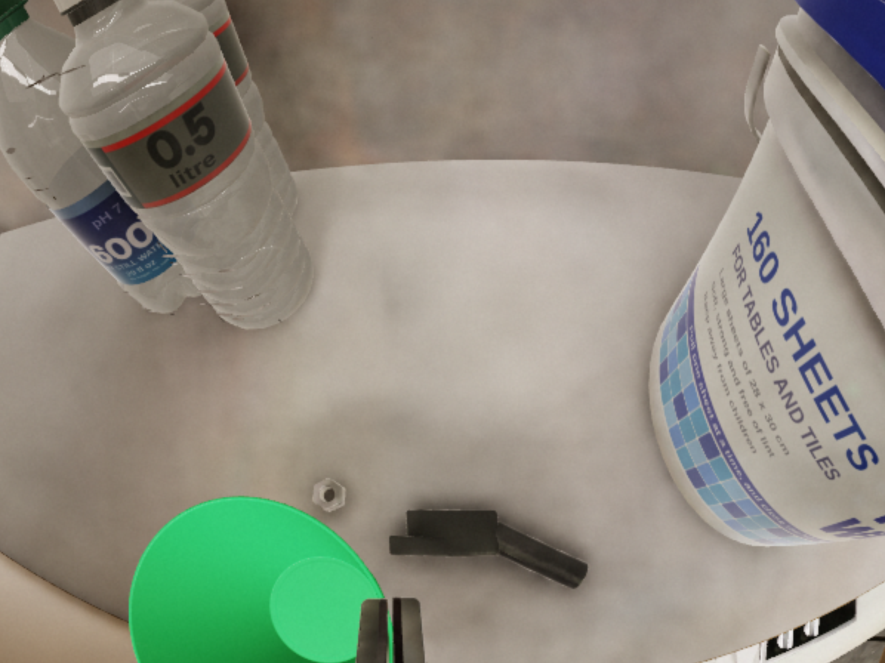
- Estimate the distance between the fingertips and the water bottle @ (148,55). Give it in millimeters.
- 178 mm.
